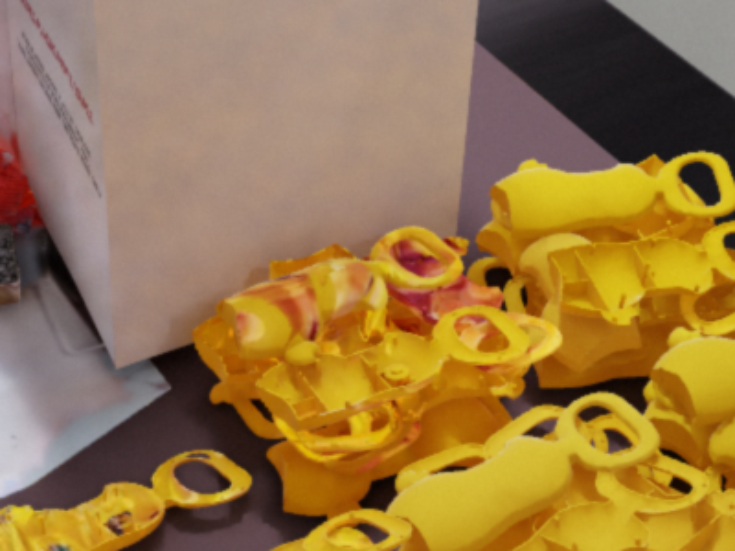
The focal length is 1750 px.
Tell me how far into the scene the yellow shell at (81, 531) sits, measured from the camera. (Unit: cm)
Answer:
Approximately 143 cm
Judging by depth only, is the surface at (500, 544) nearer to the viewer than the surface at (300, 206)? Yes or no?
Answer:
Yes
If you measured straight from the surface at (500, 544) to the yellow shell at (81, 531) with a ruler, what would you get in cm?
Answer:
Approximately 34 cm
